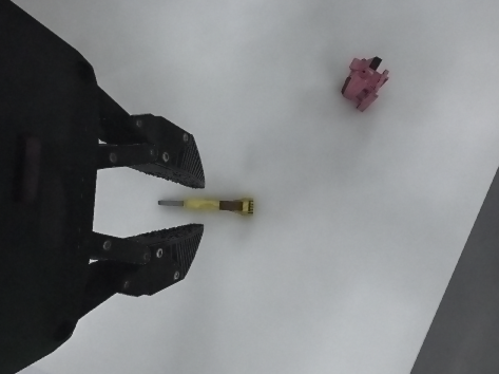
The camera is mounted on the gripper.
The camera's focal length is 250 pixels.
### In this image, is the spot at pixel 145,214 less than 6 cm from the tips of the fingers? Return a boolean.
False

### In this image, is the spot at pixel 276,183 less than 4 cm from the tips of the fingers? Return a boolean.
False

